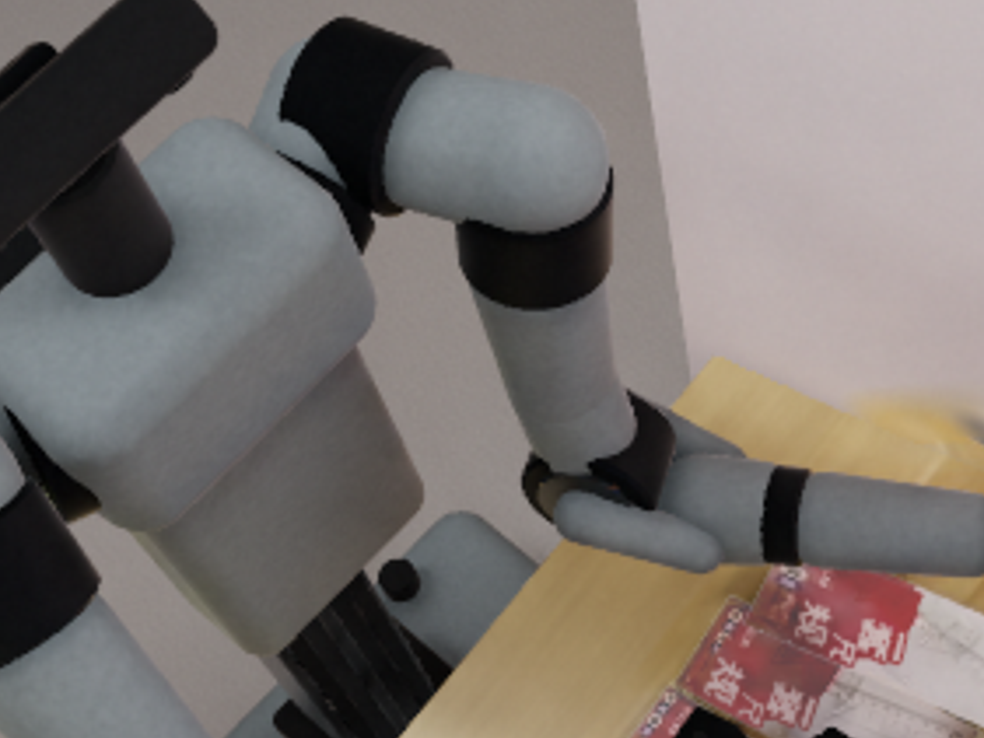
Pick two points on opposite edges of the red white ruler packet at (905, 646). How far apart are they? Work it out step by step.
Physical span ≈ 8.2 cm
Opposite edges: (888, 688), (930, 591)
Span in pixels = √((930 − 888)² + (688 − 591)²) = 106 px
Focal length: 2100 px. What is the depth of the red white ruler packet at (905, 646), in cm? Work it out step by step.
Depth = focal length × physical span / span in pixels = 2100 × 8.2 / 106 = 162.5 cm
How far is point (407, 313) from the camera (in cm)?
254.0
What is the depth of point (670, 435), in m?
1.336
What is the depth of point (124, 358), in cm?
104.9
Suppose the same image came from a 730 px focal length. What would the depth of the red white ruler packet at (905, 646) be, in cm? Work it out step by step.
Depth = focal length × physical span / span in pixels = 730 × 8.2 / 106 = 56.5 cm
